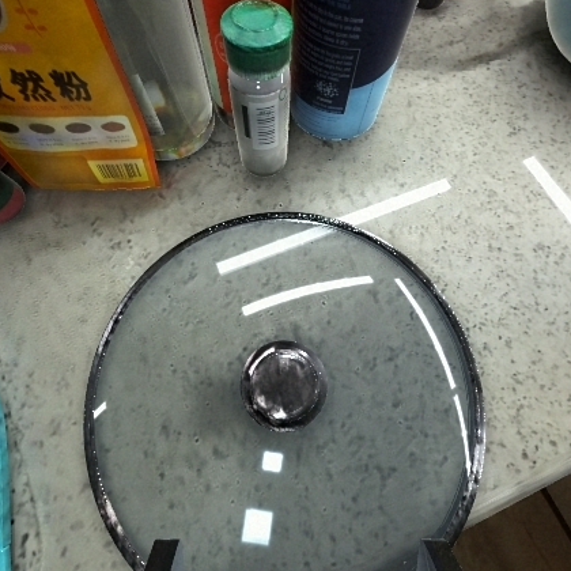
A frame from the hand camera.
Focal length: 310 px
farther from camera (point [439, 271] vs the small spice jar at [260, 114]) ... Point [439, 271]
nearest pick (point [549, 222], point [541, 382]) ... Point [541, 382]
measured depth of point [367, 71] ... 22.0 cm
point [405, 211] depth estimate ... 26.3 cm
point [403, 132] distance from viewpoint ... 28.8 cm
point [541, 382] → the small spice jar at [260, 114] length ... 26.9 cm
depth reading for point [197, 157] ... 27.5 cm
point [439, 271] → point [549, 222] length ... 10.8 cm
